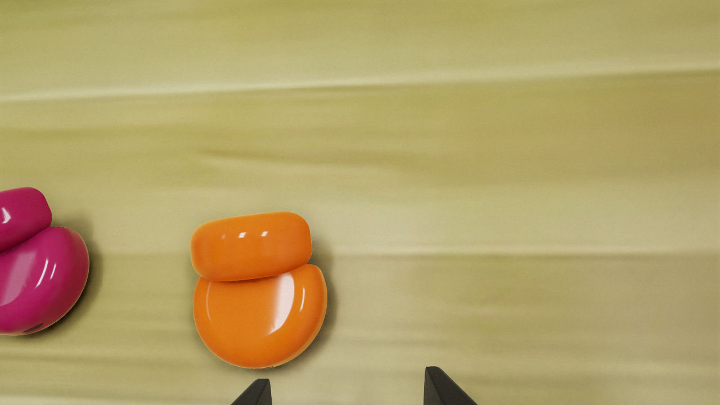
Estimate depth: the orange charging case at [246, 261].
Approx. 6.3 in
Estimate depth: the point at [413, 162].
Approx. 8.1 in
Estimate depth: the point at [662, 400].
Approx. 6.4 in
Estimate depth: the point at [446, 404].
Approx. 3.3 in
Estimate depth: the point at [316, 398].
Approx. 6.9 in
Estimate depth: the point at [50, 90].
Approx. 9.7 in
